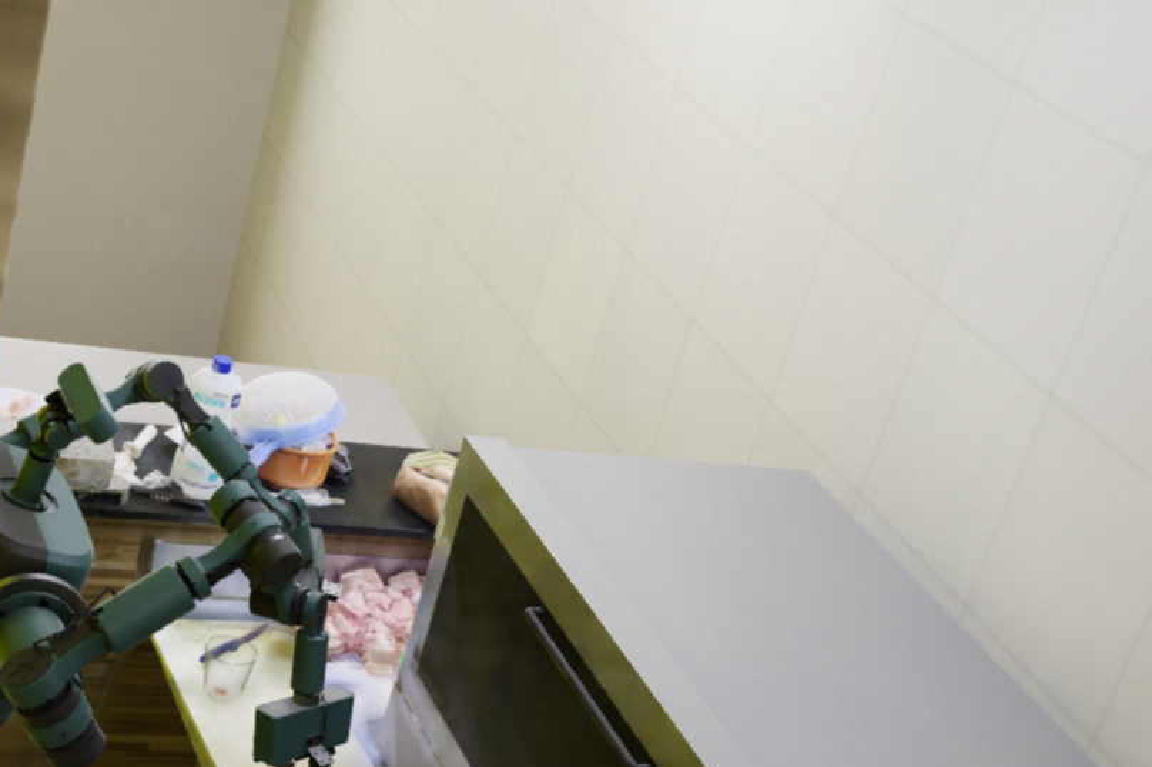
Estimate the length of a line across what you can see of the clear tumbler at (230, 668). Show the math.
Actual size: about 10.7 cm
Opposite edges: (230, 635), (230, 701)
Size in the image = 701 - 635 = 66 px
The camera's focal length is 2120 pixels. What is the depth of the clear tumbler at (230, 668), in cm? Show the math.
Distance = focal length * actual size / size in the image = 2120 * 10.7 / 66 = 343.7 cm
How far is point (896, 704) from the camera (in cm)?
255.3
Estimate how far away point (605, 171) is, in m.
4.06
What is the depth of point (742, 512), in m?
2.95
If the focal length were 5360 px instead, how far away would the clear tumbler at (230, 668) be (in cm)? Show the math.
Distance = focal length * actual size / size in the image = 5360 * 10.7 / 66 = 869.0 cm
